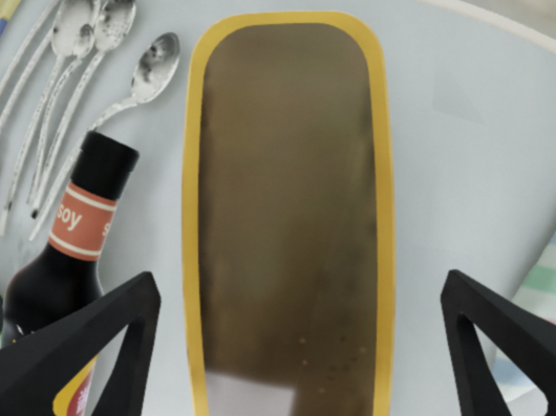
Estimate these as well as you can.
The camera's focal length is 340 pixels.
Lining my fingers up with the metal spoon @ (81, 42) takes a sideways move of 14.8 cm to the left.
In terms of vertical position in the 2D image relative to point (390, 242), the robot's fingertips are further down.
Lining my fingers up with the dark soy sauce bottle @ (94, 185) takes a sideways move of 9.5 cm to the left.
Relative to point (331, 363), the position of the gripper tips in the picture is higher.
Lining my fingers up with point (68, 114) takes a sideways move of 14.7 cm to the left.
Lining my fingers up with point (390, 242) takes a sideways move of 2.9 cm to the right.
